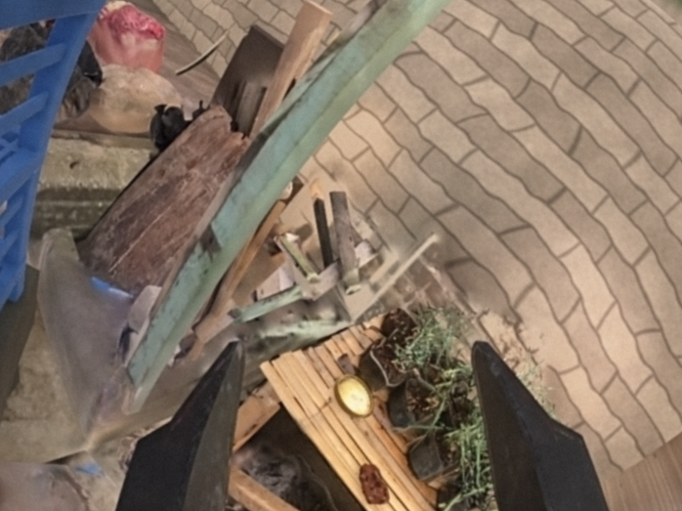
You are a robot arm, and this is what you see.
Q1. Current distance from fingertips to the green wooden beam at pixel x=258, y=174?
A1. The distance from the fingertips to the green wooden beam is 252 millimeters.

Q2. How far forward must the end effector still travel before its fingertips draw level with pixel x=37, y=98?
A2. The approach-axis offset between the TCP and pixel x=37, y=98 is 148 millimeters.

Q3. how far do the fingers have to go forward to get to pixel x=5, y=211
A3. The forward distance from the fingertips along the approach axis to pixel x=5, y=211 is 134 millimeters.

Q4. Which way should I jog the tool to line it up with pixel x=5, y=211, left or right?
A4. For alignment with pixel x=5, y=211, the direction of travel is left.

Q5. Align with pixel x=37, y=98: left or right?
A5. Relative to my fingers, pixel x=37, y=98 is on my left.

